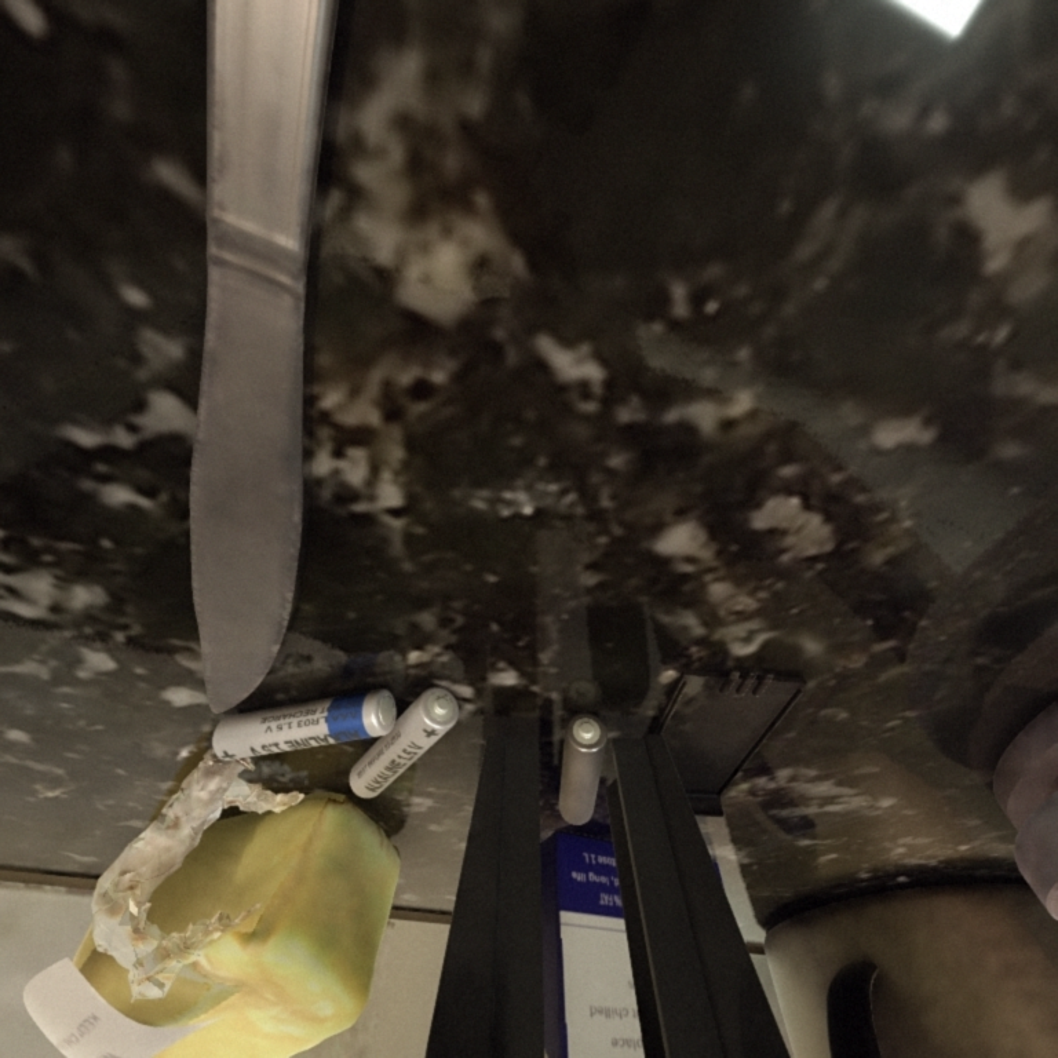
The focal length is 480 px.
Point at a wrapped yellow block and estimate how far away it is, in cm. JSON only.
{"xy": [229, 949], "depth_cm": 11.3}
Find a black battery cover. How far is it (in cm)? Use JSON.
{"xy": [717, 704], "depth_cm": 11.6}
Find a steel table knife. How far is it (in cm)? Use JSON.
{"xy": [255, 580], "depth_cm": 8.9}
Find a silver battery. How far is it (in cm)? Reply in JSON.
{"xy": [582, 761], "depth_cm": 11.5}
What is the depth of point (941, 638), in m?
0.104
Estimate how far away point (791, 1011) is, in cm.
21.1
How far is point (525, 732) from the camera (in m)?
0.127
